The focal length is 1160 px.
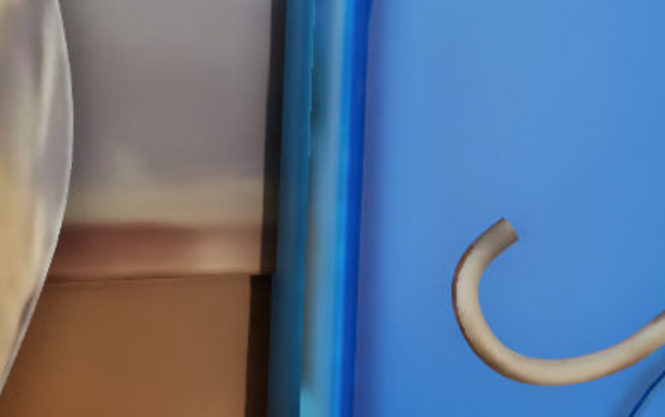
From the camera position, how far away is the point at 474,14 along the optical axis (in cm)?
12.3

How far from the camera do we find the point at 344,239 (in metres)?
0.117

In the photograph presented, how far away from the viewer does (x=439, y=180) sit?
123 mm

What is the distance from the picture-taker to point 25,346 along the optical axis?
4.63 inches

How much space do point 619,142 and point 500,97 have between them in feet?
0.048

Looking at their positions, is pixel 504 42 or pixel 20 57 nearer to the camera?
pixel 20 57

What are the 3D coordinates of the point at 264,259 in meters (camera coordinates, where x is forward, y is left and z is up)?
(0.121, 0.007, -0.005)

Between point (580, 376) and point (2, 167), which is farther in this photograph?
point (580, 376)

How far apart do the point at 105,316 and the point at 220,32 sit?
3.1 cm

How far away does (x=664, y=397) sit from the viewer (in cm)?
13.1

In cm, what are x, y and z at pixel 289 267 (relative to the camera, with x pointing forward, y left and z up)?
(11.7, 0.4, -0.6)

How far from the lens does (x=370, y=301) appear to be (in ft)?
0.400

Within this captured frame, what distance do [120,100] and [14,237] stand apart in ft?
0.081

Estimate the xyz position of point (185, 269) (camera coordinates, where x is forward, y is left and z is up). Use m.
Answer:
(0.119, 0.015, -0.006)

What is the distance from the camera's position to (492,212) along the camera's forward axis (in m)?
0.125

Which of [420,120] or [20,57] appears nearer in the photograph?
[20,57]

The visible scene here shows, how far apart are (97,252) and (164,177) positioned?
10 millimetres

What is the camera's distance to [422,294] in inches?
4.85

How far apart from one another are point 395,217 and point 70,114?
0.117ft

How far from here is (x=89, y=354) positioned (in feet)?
0.391
